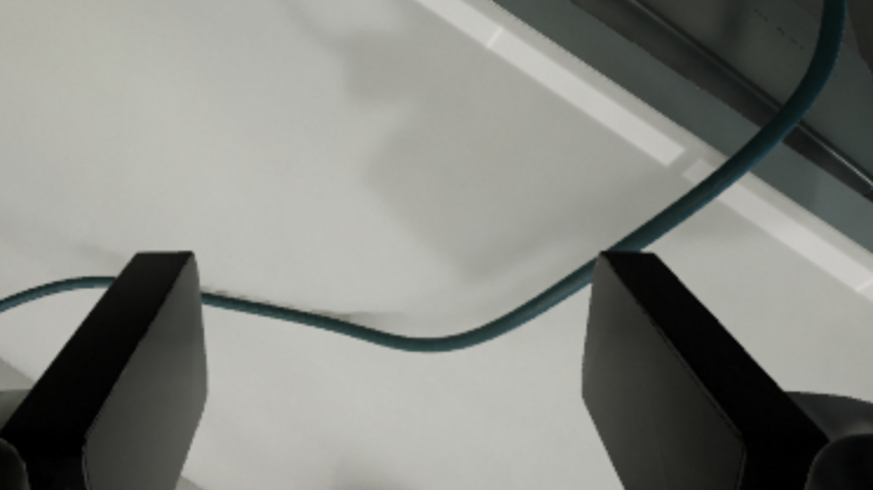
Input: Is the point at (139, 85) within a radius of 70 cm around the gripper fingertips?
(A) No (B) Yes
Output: B
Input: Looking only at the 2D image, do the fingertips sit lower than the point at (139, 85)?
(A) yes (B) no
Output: A
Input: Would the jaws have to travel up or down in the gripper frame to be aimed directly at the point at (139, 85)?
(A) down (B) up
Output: A
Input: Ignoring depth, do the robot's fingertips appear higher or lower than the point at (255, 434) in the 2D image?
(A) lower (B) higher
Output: B
